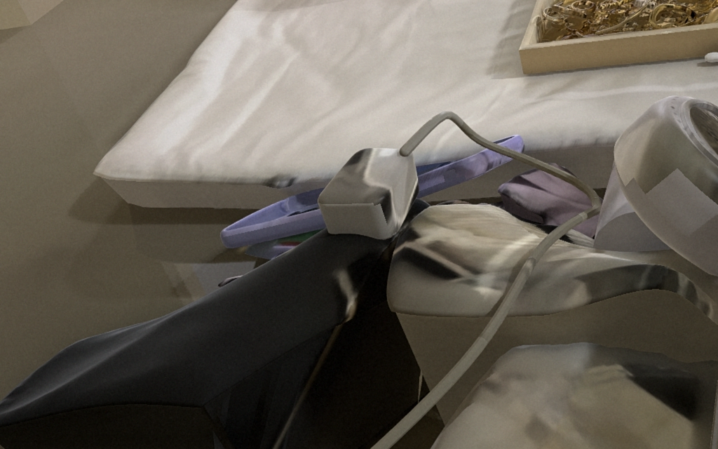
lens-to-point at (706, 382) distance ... 27 centimetres
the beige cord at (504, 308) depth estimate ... 26 centimetres
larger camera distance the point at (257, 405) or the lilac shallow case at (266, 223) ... The lilac shallow case at (266, 223)
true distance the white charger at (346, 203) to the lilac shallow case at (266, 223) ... 10 centimetres
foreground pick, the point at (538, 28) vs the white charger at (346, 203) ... The white charger at (346, 203)
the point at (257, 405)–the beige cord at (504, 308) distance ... 11 centimetres
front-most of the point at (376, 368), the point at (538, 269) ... The point at (538, 269)
